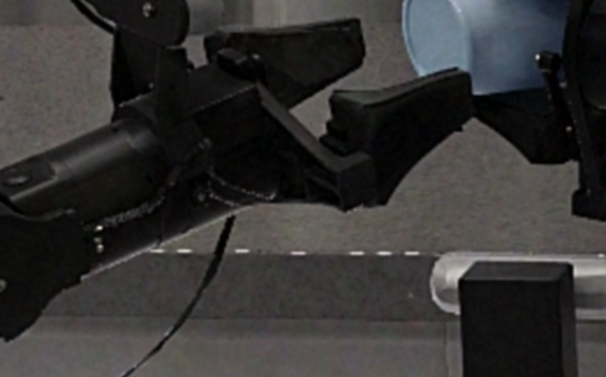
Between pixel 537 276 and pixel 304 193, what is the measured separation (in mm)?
216

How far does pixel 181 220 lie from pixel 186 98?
54 millimetres

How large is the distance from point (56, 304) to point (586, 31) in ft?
2.005

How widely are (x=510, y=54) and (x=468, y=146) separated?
0.681 m

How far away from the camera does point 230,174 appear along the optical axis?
5.579 feet

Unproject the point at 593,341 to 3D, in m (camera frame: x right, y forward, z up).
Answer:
(0.160, 2.195, -0.084)

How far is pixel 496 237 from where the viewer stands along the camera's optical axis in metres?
2.214

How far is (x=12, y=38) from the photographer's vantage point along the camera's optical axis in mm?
2854

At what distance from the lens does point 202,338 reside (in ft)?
7.399

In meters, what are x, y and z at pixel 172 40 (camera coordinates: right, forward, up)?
(-0.055, 1.664, 0.062)

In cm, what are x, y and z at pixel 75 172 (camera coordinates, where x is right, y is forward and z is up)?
(-9.6, 167.6, 0.7)

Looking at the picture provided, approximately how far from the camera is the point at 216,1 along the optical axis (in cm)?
167.4

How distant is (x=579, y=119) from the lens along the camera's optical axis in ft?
5.702

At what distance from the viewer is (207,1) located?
167.1cm

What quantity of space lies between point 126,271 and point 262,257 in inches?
3.20

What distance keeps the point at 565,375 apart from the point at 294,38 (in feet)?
1.027

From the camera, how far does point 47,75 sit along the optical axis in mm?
2720

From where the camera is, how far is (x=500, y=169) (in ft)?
7.772
